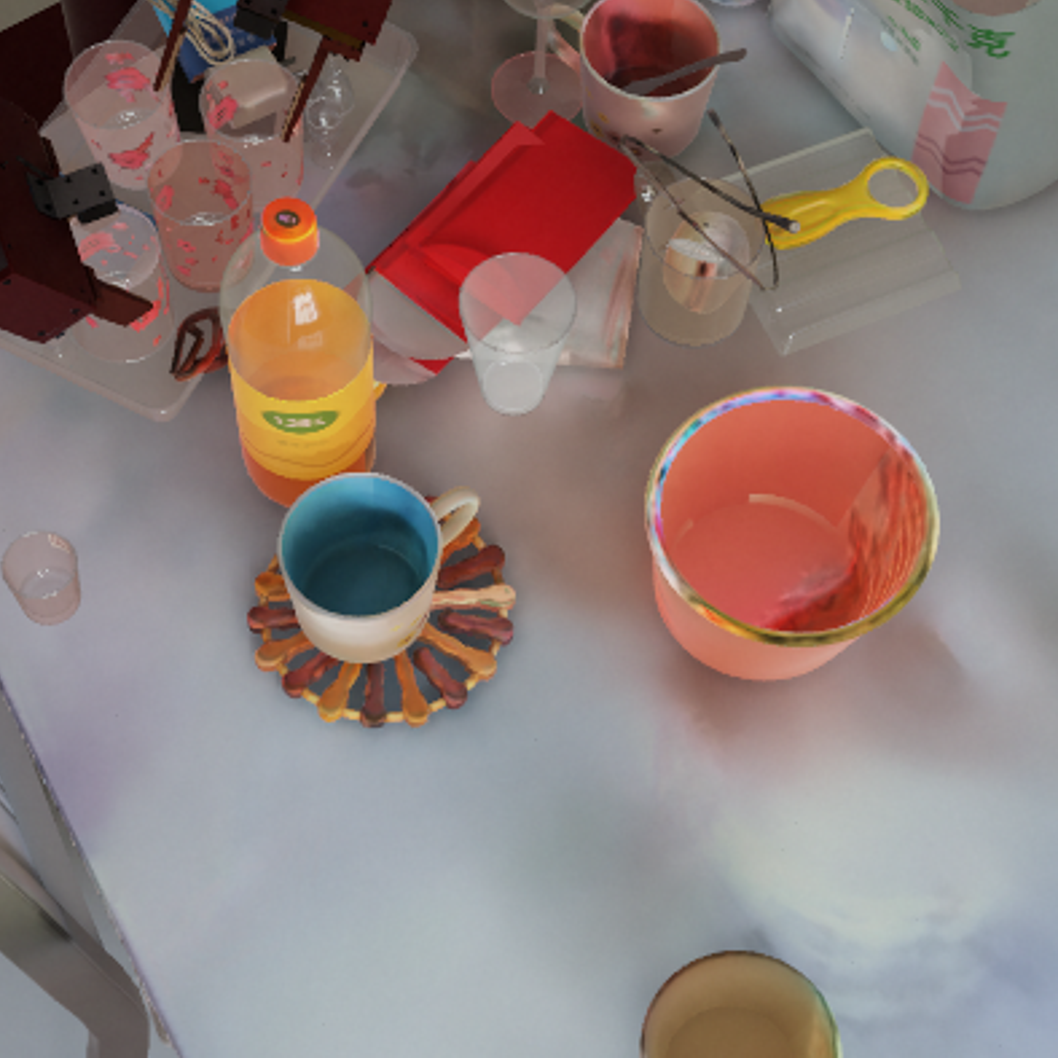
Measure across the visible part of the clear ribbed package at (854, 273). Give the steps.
Physical size ≈ 13.9 cm
Edges: (754, 311), (940, 241)
Size in the image = √((940 − 754)² + (311 − 241)²) = 199 px
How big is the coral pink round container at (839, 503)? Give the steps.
Physical size ≈ 18.2 cm
Edges: (658, 605), (906, 440)
Size in the image = √((906 − 658)² + (605 − 440)²) = 298 px
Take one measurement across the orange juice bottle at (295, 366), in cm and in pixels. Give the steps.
Physical size ≈ 8.3 cm
Edges: (231, 368), (372, 364)
Size in the image = √((372 − 231)² + (368 − 364)²) = 141 px
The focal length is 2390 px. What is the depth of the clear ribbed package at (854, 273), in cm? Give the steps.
Distance = focal length × physical size / size in the image = 2390 × 13.9 / 199 = 166.9 cm
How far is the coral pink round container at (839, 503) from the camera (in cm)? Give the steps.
Distance = focal length × physical size / size in the image = 2390 × 18.2 / 298 = 146.0 cm
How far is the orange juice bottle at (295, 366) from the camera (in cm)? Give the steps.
Distance = focal length × physical size / size in the image = 2390 × 8.3 / 141 = 140.7 cm
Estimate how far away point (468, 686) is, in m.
1.478
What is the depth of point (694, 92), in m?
1.605
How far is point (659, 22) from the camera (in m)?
1.667
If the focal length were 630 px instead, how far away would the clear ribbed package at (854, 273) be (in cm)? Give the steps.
Distance = focal length × physical size / size in the image = 630 × 13.9 / 199 = 44.0 cm
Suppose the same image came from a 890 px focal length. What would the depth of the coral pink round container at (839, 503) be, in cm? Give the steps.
Distance = focal length × physical size / size in the image = 890 × 18.2 / 298 = 54.4 cm
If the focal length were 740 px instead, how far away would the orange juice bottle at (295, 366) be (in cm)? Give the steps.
Distance = focal length × physical size / size in the image = 740 × 8.3 / 141 = 43.6 cm
